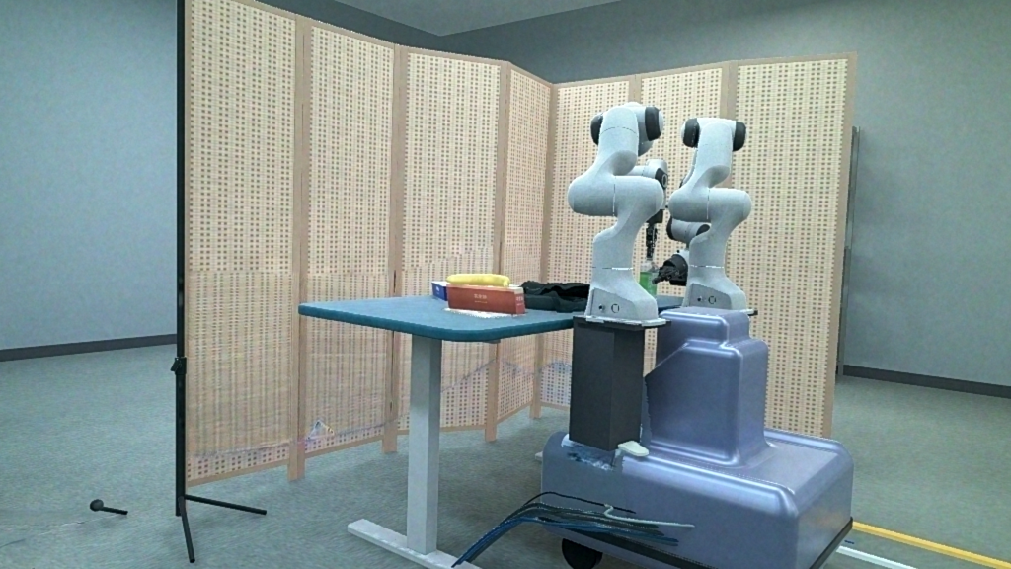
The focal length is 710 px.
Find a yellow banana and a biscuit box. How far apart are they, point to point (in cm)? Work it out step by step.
Yellow banana: pixel (475, 278), depth ≈ 204.5 cm
Biscuit box: pixel (513, 297), depth ≈ 198.3 cm
Gap in the image plane ≈ 12.3 cm
Depth gap = 204.5 - 198.3 = 6.2 cm
Straight-line distance = √(gap in the image plane² + depth gap²) = √(12.3² + 6.2²) = 13.8 cm
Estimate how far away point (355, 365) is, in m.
2.907
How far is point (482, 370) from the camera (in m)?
3.252
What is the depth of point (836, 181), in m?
2.879
